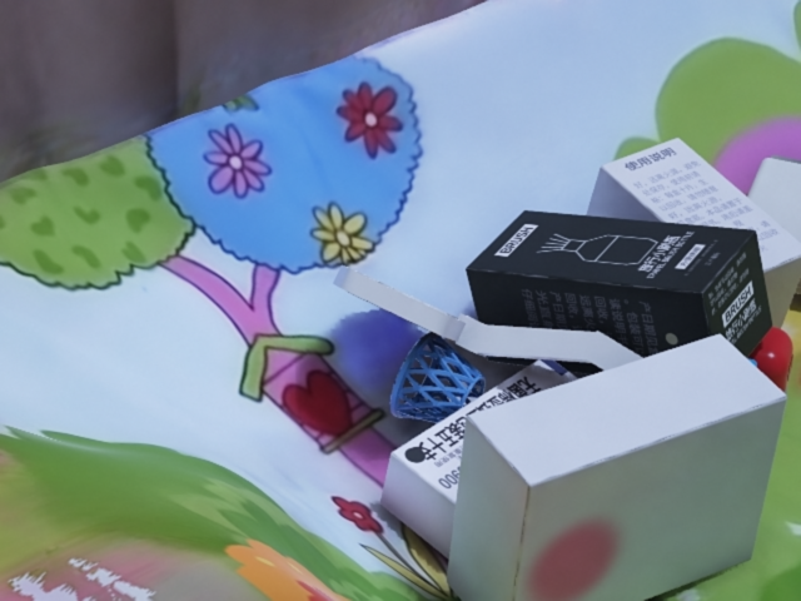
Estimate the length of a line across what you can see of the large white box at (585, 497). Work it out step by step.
Real size ~ 9.8 cm
Endpoints: (450, 541), (779, 435)
Size in the image = sqrt((779 - 450)**2 + (541 - 435)**2) = 346 px
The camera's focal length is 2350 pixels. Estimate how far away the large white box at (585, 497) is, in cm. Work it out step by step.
Distance = focal length * real size / size in the image = 2350 * 9.8 / 346 = 66.6 cm
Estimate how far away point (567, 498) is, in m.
0.63
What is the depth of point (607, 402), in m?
0.65
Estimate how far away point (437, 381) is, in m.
0.71
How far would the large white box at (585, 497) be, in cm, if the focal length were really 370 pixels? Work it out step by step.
Distance = focal length * real size / size in the image = 370 * 9.8 / 346 = 10.5 cm
